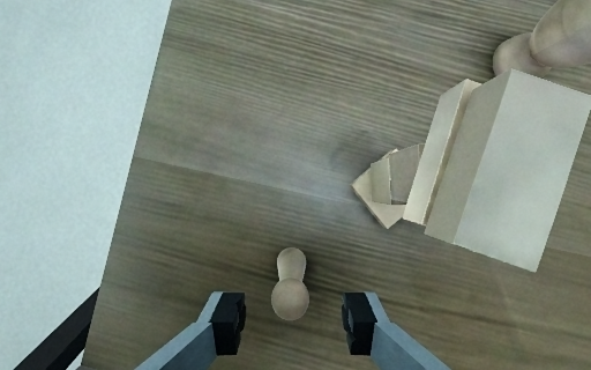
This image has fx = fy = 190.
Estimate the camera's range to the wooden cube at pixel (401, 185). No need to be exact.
11 cm
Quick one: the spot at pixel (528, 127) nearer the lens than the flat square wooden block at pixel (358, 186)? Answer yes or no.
yes
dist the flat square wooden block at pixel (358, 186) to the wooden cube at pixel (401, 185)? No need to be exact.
4 cm
